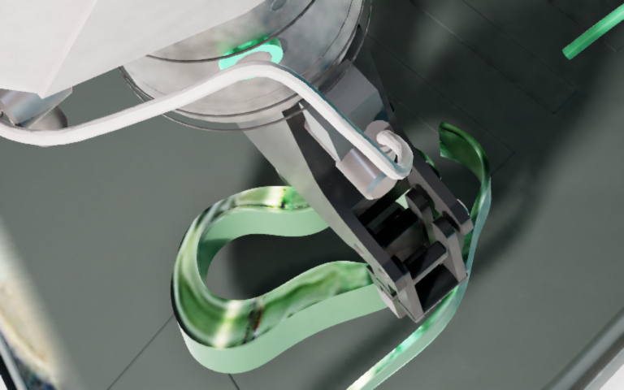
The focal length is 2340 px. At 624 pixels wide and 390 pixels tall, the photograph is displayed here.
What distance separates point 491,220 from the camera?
0.71 meters

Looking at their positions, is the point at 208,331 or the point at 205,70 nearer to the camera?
the point at 205,70

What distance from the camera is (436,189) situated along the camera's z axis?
22.68 inches

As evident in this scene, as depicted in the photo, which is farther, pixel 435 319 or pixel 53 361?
pixel 53 361

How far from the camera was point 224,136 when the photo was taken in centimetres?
72.4

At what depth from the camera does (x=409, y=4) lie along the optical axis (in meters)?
0.74

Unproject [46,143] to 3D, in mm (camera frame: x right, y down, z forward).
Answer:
(-54, -11, 477)

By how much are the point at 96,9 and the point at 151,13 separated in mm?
14

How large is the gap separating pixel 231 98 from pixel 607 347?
9.66 inches

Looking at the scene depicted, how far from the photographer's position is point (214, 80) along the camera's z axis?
1.486 feet

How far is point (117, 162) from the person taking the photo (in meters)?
0.72

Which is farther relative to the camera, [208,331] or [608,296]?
[608,296]

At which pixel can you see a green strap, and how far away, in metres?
(353, 289), 0.640 metres

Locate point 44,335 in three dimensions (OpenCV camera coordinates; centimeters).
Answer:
(-7.9, 4.2, 69.5)

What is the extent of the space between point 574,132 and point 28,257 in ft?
0.56

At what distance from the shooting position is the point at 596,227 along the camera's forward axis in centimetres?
70.9

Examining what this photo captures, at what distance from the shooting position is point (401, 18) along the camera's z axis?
29.25 inches

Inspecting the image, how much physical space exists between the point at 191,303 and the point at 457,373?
9.1 centimetres
